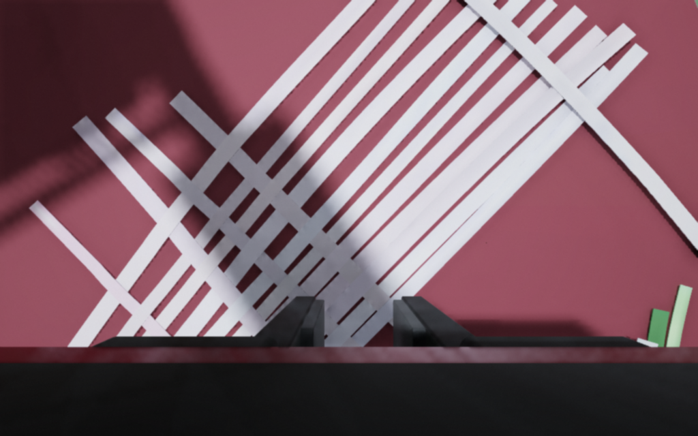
Q1. Would you say the white strip @ (x=690, y=231) lies more than 0.41 m from where the camera is?
A1. Nope

Q2. Compute the depth of pixel (x=130, y=51) in camera coordinates. A rough figure will do.
A2. 0.19 m

Q3. Range to pixel (x=512, y=300)? A rough figure will do.
A3. 0.19 m

Q4. How far from the camera would you say pixel (x=431, y=60) is? A rough figure will do.
A4. 0.19 m

Q5. Is pixel (x=202, y=387) less than 0.02 m away from where the picture was taken?
A5. Nope

Q6. Please report the distance between the lens and pixel (x=520, y=104). A rough figure will do.
A6. 0.19 m

